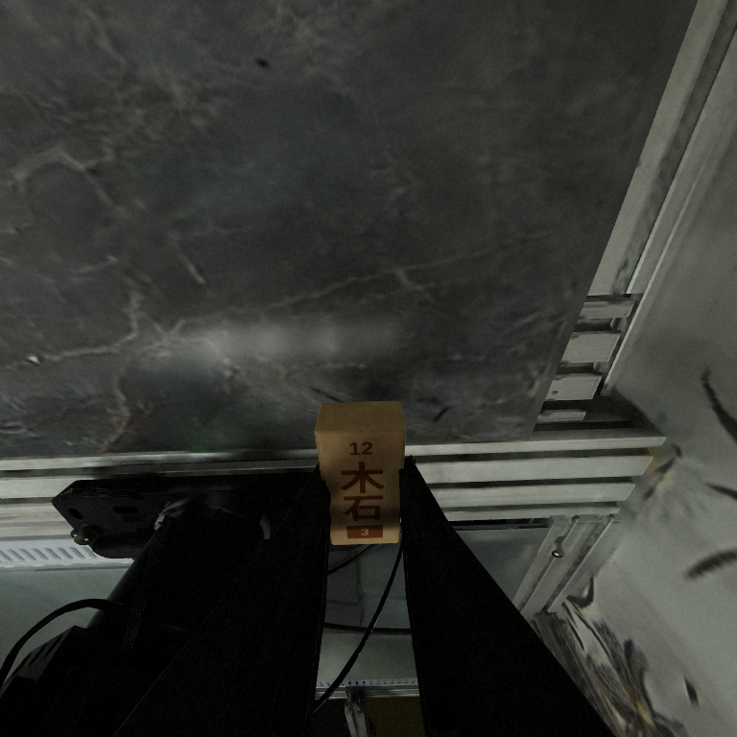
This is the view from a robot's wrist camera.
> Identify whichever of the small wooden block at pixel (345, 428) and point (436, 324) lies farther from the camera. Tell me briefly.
Farther: point (436, 324)
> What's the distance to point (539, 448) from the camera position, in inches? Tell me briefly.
Estimated at 7.0 in.
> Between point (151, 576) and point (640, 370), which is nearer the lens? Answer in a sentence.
Point (151, 576) is in front.
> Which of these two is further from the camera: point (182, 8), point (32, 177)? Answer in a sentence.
I think point (32, 177).
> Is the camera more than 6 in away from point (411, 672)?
yes
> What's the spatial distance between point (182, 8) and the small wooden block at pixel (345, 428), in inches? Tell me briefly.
roughly 5.9 in
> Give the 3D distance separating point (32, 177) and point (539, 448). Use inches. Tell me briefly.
roughly 12.0 in
